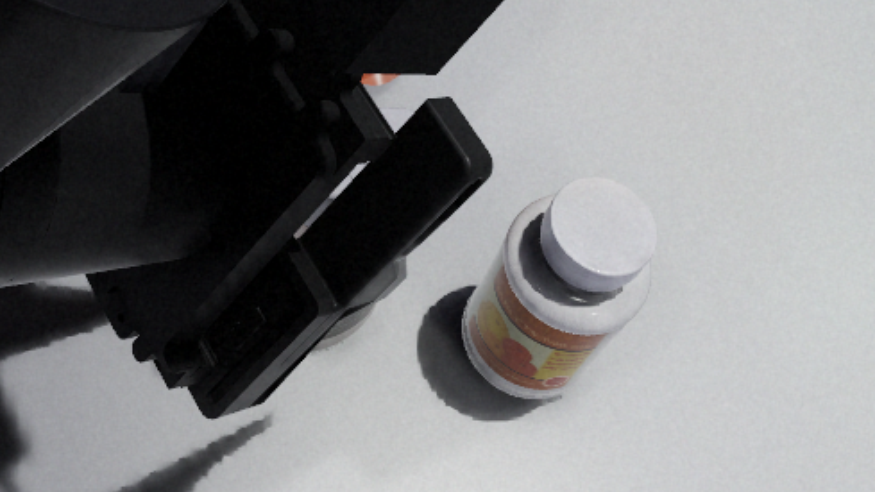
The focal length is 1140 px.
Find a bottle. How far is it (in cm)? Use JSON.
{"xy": [548, 356], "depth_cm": 41.5}
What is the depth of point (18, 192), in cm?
20.1
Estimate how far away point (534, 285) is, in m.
0.394
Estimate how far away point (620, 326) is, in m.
0.402
